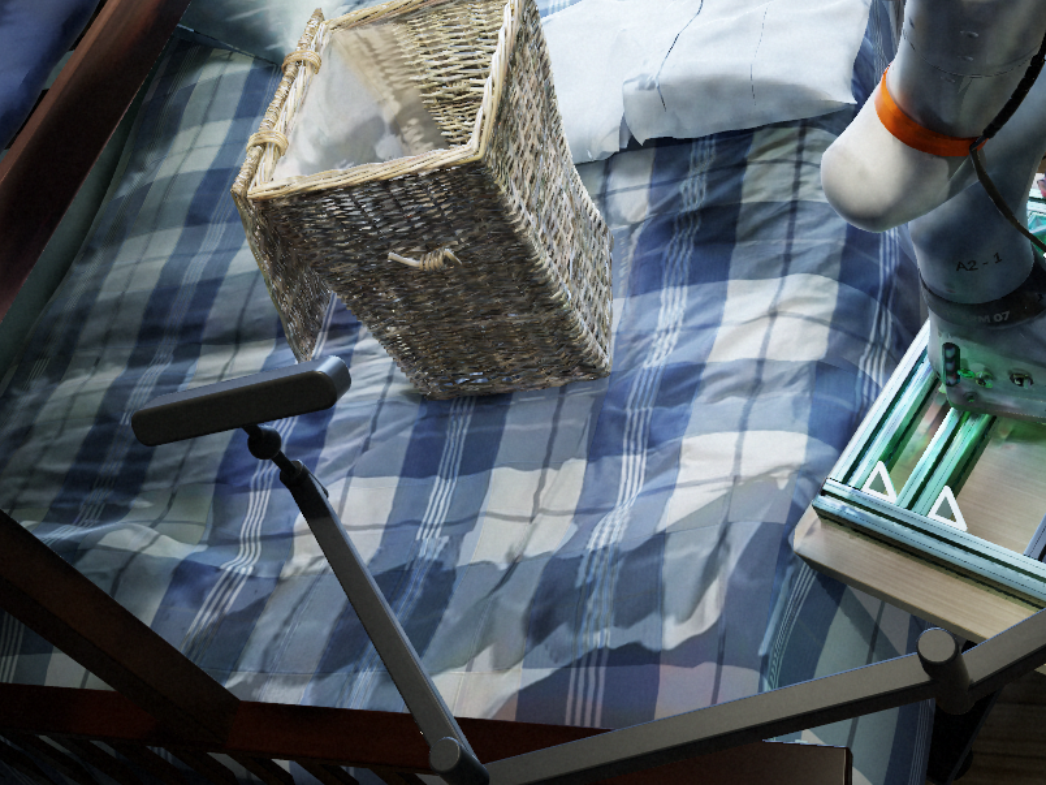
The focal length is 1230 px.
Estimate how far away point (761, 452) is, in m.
1.48
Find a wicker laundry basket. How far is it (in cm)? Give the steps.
Location: (359, 129)
Edge pixels: (378, 5), (460, 396)
Size in the image = sqrt((460 - 378)^2 + (396 - 5)^2) = 400 px
Real size: about 57.2 cm
Depth = focal length * real size / size in the image = 1230 * 57.2 / 400 = 175.9 cm
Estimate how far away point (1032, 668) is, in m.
0.69
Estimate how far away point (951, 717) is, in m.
1.81
